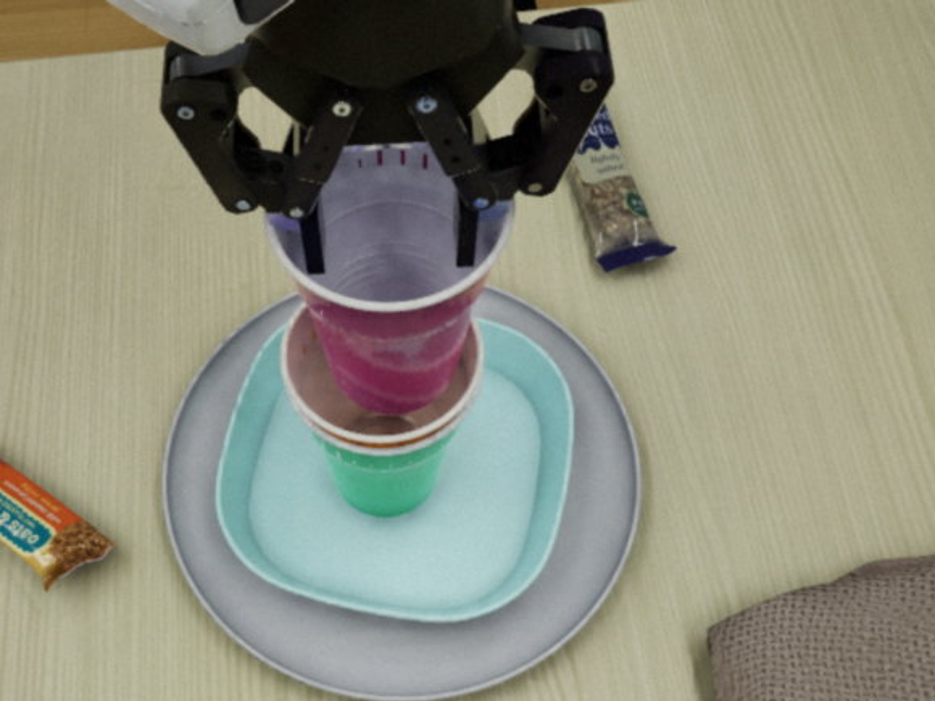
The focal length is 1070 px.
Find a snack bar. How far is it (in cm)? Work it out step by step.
Location: (603, 173)
Edges: (577, 207), (633, 180)
Apparent size = sqrt((633 - 577)**2 + (207 - 180)**2) = 62 px
Physical size ~ 3.8 cm
Depth = focal length * physical size / apparent size = 1070 * 3.8 / 62 = 65.6 cm
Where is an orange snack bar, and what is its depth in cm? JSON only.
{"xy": [36, 542], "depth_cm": 57.8}
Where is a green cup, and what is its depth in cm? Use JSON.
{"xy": [374, 471], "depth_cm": 51.1}
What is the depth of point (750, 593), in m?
0.57
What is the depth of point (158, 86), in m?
0.75
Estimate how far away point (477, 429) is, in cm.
61.0
